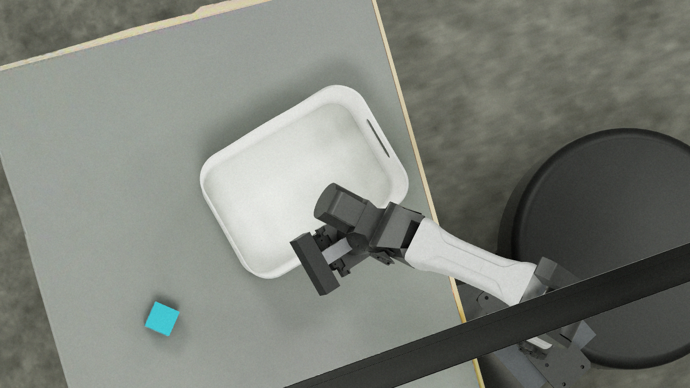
The blue cube located at (157,317) is approximately 0.04m in width.
The photo places the blue cube located at (157,317) at a depth of 3.13m.
